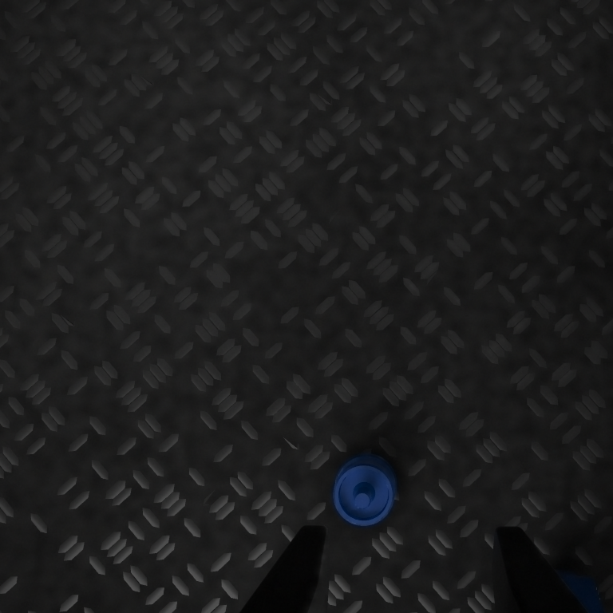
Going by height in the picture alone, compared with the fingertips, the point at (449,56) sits higher.
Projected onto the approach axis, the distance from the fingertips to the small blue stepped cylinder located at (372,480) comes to 0.04 metres.
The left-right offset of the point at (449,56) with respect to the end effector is 0.01 metres right.
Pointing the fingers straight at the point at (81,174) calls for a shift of 0.08 metres left and 0.04 metres up.
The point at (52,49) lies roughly 0.15 metres from the fingertips.
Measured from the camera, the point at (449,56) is 0.18 metres away.
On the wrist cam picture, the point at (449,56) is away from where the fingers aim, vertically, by 0.06 metres up.
